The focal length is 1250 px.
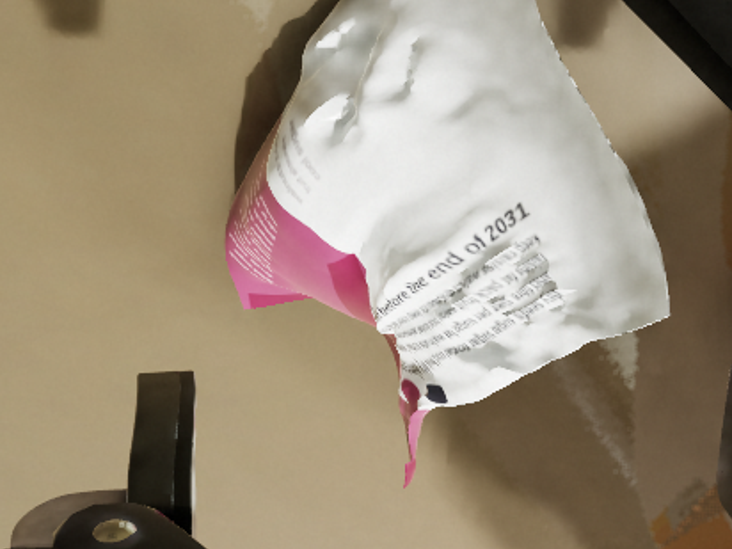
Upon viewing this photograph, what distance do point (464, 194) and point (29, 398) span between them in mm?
151

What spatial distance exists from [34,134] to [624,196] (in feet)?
0.367

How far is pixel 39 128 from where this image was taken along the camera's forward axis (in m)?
0.222

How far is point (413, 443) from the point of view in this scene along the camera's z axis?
23.1 centimetres

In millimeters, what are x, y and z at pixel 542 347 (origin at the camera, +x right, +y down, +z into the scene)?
(26, 11, 184)

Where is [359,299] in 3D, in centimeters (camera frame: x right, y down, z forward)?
(-0.1, 0.4, 21.3)

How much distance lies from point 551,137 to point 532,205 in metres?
0.010

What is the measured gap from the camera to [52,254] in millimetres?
251

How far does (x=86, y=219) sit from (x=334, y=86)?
0.071 meters

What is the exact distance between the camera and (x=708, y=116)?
0.227 m

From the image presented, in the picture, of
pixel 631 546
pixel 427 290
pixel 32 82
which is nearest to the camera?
pixel 427 290

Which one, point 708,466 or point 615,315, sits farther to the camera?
point 708,466

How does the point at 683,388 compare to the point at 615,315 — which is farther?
the point at 683,388

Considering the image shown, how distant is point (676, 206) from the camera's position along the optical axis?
24.7 cm

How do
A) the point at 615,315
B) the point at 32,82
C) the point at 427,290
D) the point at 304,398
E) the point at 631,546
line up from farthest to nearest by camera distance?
the point at 631,546 > the point at 304,398 > the point at 32,82 > the point at 427,290 > the point at 615,315

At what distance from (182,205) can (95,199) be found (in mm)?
17

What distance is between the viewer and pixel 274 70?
0.213m

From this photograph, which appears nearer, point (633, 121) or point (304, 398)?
point (633, 121)

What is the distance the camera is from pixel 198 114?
221mm

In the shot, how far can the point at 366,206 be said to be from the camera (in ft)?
0.639

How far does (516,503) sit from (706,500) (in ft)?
0.174

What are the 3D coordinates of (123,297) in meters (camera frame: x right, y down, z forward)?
(-0.052, 0.005, 0.263)

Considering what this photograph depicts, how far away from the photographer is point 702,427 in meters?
0.317
